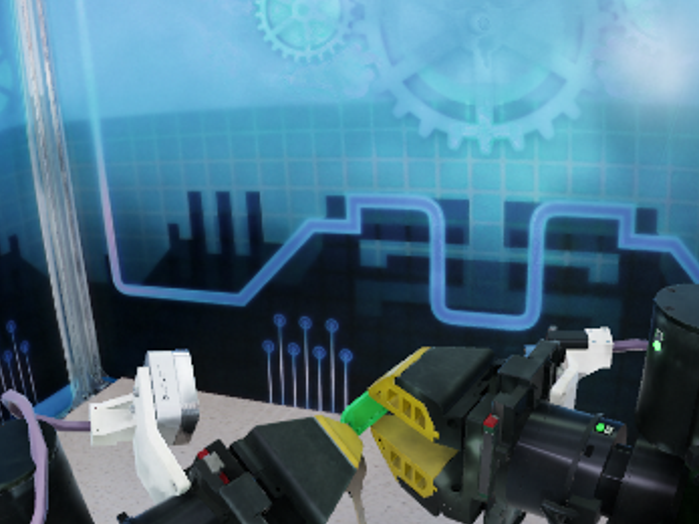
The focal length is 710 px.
Length of the straight line joining the point at (162,174) and the point at (131,265), in centimetres? Tell me briefly.
Answer: Best guess: 14.9 centimetres.
I want to know how far the point at (462,301) is from the camera. I need it in centimetres. Tell me briefly.
Answer: Around 82.9 centimetres.
How far is the point at (281,510) from me, looking through this camera, in centimetres? Tell me briefly.
Answer: 32.8 centimetres.
Which of the point at (131,265) and the point at (548,71) is at the front, depth-wise? Tell me briefly.
Answer: The point at (548,71) is closer to the camera.
Determine whether the point at (530,383) or the point at (162,174) is closer to the camera. Tell me briefly.
Answer: It looks like the point at (530,383) is nearer.
